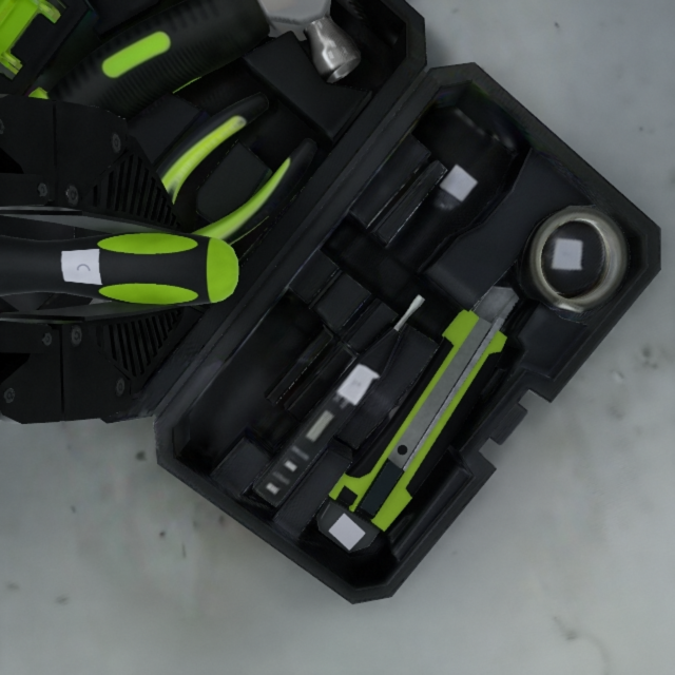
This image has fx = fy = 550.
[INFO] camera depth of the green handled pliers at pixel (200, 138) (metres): 0.265
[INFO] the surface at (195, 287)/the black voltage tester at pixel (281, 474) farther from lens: black voltage tester at pixel (281, 474)
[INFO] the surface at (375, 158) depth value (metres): 0.261
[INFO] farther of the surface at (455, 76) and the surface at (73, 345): surface at (455, 76)
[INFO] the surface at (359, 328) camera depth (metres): 0.280
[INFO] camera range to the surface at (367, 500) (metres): 0.287
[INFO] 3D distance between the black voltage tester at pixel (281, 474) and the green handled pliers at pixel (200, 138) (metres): 0.170
